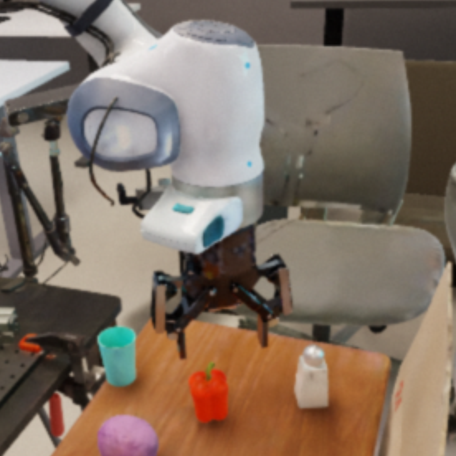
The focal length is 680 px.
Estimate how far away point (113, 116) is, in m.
0.60
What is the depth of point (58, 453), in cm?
79.0
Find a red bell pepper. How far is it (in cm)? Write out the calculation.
Pixel: (202, 385)
Edges: (205, 370), (215, 419)
Size in the image = sqrt((215 - 205)^2 + (419 - 370)^2) = 50 px
Physical size: about 6.2 cm
Distance from the camera = focal length * physical size / size in the image = 680 * 6.2 / 50 = 84.3 cm
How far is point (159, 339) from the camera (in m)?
0.97
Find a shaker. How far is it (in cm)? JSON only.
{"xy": [311, 356], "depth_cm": 79.6}
